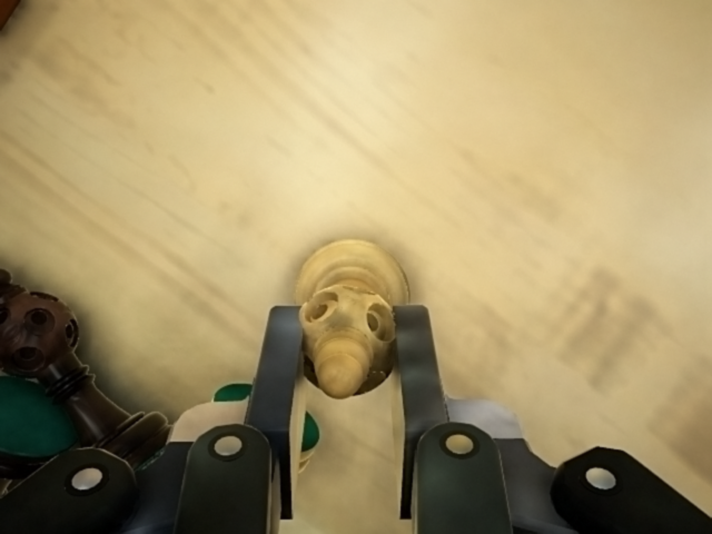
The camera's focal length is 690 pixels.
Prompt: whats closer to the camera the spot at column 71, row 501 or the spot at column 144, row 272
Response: the spot at column 71, row 501

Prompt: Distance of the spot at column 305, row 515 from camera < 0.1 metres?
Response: no

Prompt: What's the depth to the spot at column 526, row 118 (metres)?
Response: 0.174 metres

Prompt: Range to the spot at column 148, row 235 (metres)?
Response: 0.179 metres

